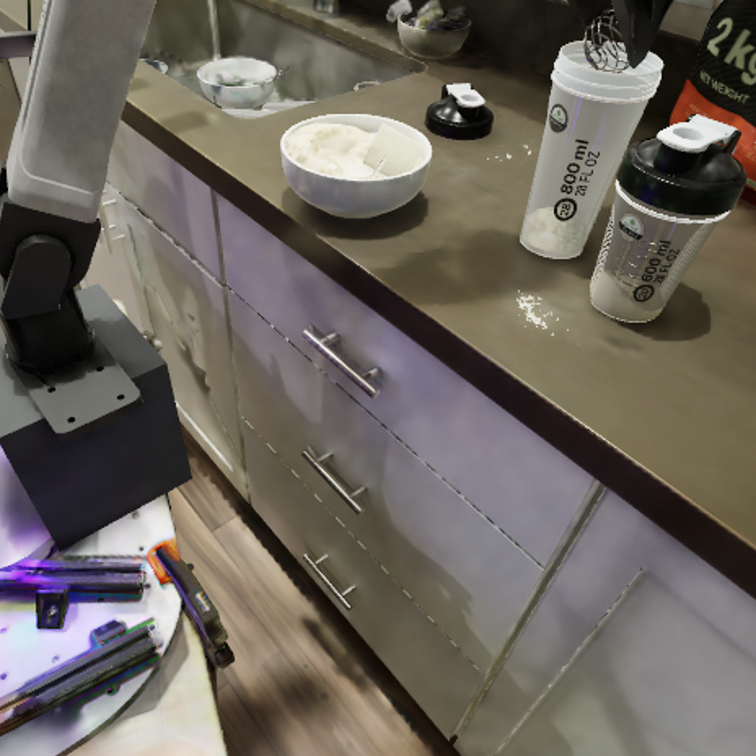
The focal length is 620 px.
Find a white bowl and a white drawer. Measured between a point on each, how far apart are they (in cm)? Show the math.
White bowl: at (334, 194), depth ≈ 63.1 cm
White drawer: at (294, 512), depth ≈ 116.0 cm
Gap in the image plane ≈ 43.6 cm
Depth gap = 116.0 - 63.1 = 52.9 cm
Total distance = √(gap in the image plane² + depth gap²) = √(43.6² + 52.9²) = 68.6 cm
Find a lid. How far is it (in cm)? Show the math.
Position in the image: (696, 183)
Edge pixels: (631, 145), (744, 184)
Apparent size = √((744 - 631)² + (184 - 145)²) = 120 px
Physical size ≈ 9.2 cm
Depth = focal length · physical size / apparent size = 620 · 9.2 / 120 = 47.5 cm
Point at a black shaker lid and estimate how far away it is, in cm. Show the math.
Position in the image: (473, 124)
Edge pixels: (427, 111), (492, 111)
Apparent size = 492 - 427 = 65 px
Physical size ≈ 9.1 cm
Depth = focal length · physical size / apparent size = 620 · 9.1 / 65 = 86.8 cm
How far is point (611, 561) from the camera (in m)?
0.55
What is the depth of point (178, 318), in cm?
120.8
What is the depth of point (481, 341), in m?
0.56
